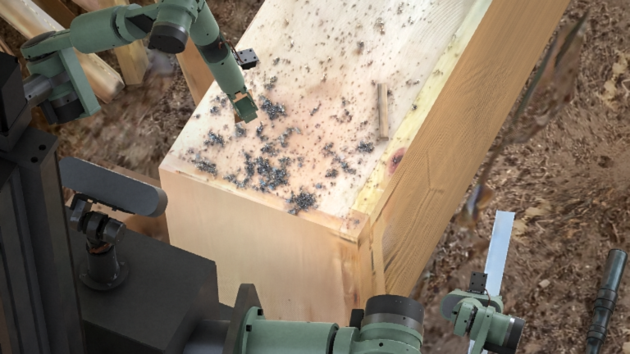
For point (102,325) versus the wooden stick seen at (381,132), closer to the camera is point (102,325).
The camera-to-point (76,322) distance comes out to three hundred thirty centimetres.
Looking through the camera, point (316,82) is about four hundred nineteen centimetres away.
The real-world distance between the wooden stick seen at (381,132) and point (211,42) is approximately thirty-six centimetres.
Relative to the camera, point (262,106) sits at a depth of four hundred sixteen centimetres.
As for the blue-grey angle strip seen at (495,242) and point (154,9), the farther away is the blue-grey angle strip seen at (495,242).
